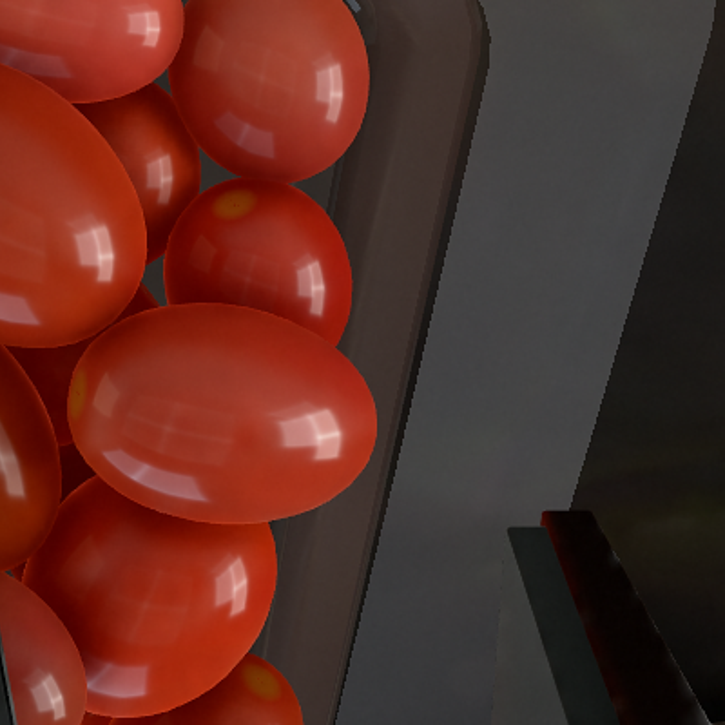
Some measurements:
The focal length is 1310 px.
How far left or right of the fingertips is the red cherry tomato located at (57, 207)? No need to be exact.
Left by 0.02m.

With 0.043m more along my pointing direction, would I still be short of the red cherry tomato located at (57, 207)? (Y/N)
N.

Vertically, in the tool's frame, how far is it from the tool tip's line to the red cherry tomato located at (57, 207)? No need to be exact.
Up by 0.03m.

